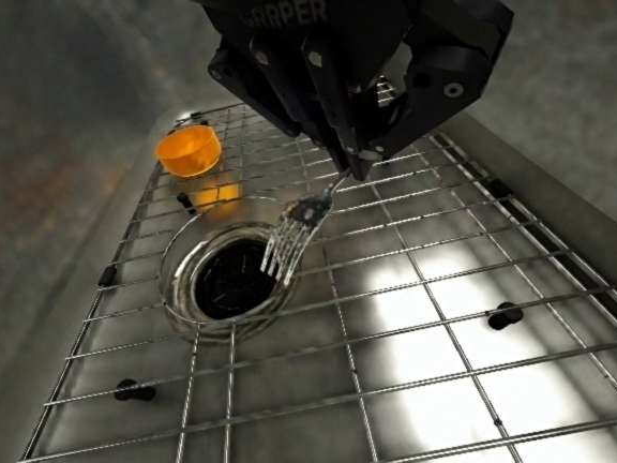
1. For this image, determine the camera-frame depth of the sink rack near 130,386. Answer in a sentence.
Its depth is about 0.149 metres.
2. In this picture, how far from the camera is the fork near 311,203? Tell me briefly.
Looks like 0.143 metres.
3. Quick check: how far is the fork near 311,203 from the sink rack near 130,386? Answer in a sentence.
It's about 0.160 metres.
